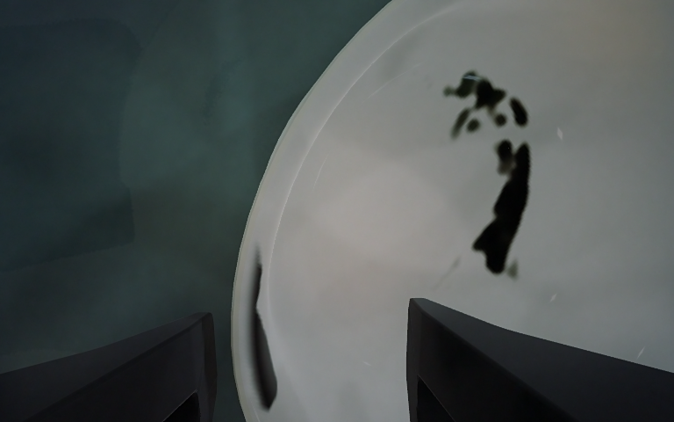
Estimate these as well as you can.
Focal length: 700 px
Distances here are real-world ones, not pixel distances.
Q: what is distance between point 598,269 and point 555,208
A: 0.018 m
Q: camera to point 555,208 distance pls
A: 0.174 m
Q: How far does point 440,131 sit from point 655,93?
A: 0.045 m
